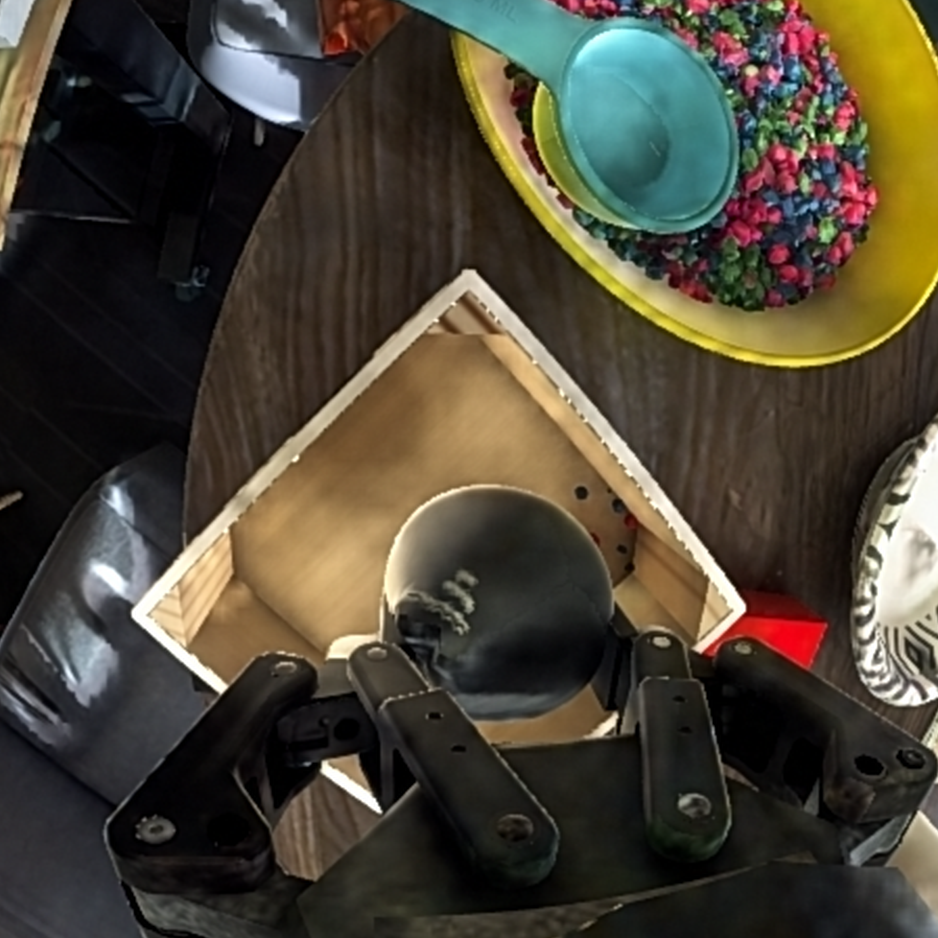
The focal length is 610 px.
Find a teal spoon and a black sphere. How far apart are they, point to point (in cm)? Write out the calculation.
Teal spoon: pixel (623, 132), depth ≈ 15.5 cm
Black sphere: pixel (477, 585), depth ≈ 13.0 cm
Offset across the image ≈ 14.2 cm
Depth offset = 15.5 − 13.0 = 2.5 cm
Straight-line distance = √(offset across the image² + depth offset²) = √(14.2² + 2.5²) = 14.4 cm
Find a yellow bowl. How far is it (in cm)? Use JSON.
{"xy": [895, 53], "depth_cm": 11.8}
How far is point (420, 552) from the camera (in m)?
0.140
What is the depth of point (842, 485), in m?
0.217
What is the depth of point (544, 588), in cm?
13.0
